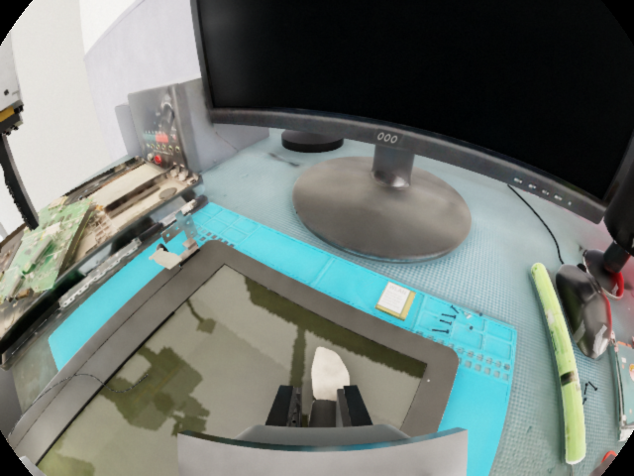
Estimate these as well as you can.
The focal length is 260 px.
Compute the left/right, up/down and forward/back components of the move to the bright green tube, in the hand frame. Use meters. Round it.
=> right 0.21 m / down 0.03 m / forward 0.01 m
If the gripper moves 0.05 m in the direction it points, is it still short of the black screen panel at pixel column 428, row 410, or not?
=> no
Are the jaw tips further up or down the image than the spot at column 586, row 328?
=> down
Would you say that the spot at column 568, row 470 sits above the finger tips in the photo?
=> no
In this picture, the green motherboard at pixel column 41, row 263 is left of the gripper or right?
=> left
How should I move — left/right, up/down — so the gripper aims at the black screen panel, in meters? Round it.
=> right 0.07 m / down 0.02 m
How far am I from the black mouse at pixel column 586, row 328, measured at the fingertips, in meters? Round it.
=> 0.26 m
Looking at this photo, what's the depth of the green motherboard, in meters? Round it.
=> 0.17 m
